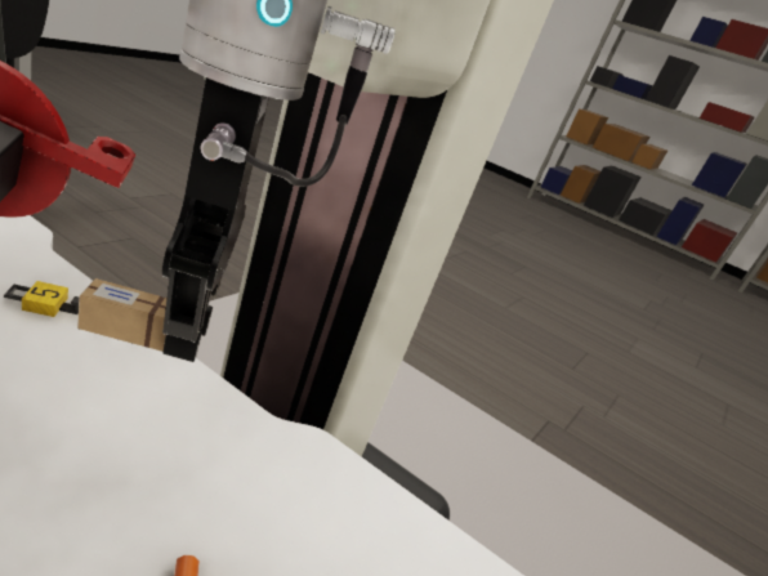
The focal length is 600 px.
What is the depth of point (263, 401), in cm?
88.8
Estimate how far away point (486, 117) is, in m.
0.671
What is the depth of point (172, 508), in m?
0.387
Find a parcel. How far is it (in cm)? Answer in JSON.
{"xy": [105, 318], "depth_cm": 33.8}
